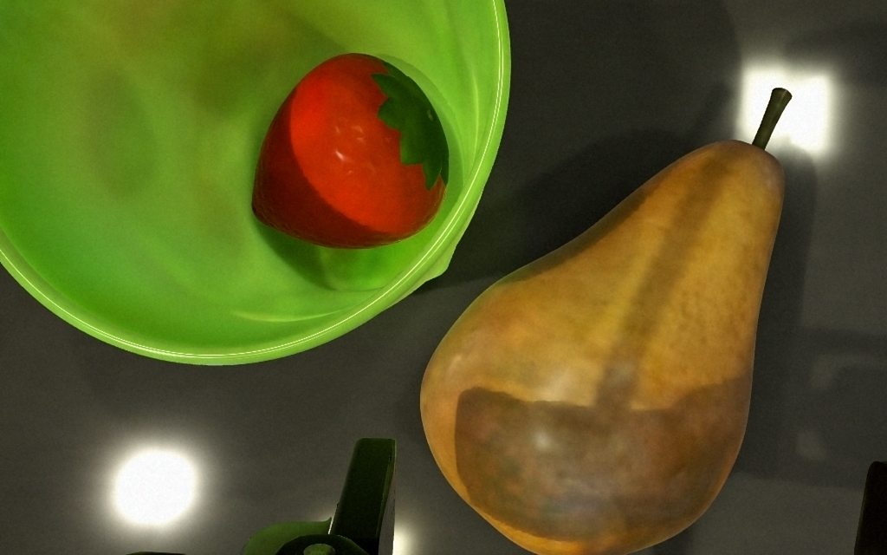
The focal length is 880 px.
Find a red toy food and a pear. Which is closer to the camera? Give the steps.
Red toy food: at (363, 170), depth: about 19.3 cm
Pear: at (546, 418), depth: about 17.0 cm
Compare the depths: 17.0 < 19.3
Closer: pear
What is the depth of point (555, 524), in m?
0.174
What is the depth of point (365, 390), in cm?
23.7
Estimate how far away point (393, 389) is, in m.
0.236
